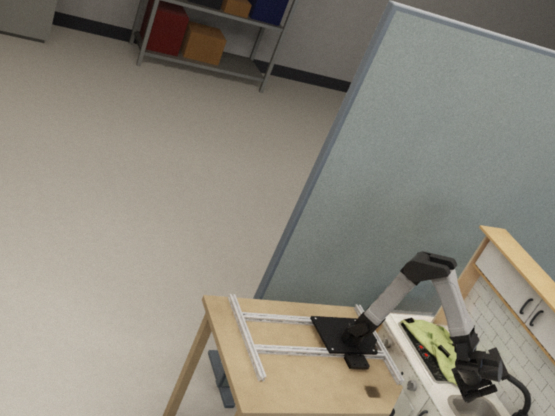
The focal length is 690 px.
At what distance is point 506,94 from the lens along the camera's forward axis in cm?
218.3

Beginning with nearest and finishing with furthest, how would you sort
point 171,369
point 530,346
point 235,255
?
point 530,346
point 171,369
point 235,255

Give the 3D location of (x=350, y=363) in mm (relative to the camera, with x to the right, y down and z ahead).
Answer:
(222, 473, 2107)

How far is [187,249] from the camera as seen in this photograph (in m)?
3.304

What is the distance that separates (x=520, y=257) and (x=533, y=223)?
38.9 cm

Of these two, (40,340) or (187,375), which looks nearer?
(187,375)

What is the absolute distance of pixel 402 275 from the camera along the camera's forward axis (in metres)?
1.993

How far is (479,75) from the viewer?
2107mm

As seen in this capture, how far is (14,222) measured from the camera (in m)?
2.989

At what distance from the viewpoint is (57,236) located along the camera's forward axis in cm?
302.1

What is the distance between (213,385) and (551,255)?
1402 mm

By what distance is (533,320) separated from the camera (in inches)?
84.07

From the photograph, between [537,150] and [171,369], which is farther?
[171,369]

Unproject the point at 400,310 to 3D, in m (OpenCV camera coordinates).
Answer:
(0.447, 0.371, 2.522)

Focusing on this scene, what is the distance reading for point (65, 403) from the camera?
2.298 m

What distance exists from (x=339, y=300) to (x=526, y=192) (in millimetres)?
763

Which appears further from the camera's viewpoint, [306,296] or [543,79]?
[306,296]

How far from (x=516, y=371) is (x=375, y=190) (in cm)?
74.1

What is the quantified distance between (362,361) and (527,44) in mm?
1078

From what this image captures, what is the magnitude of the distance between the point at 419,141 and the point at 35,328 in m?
1.536

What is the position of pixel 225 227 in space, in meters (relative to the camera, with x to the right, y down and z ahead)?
(-0.274, 0.103, 3.591)

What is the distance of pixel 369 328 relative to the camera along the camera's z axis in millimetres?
2098

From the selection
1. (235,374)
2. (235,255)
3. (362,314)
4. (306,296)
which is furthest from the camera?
(235,255)
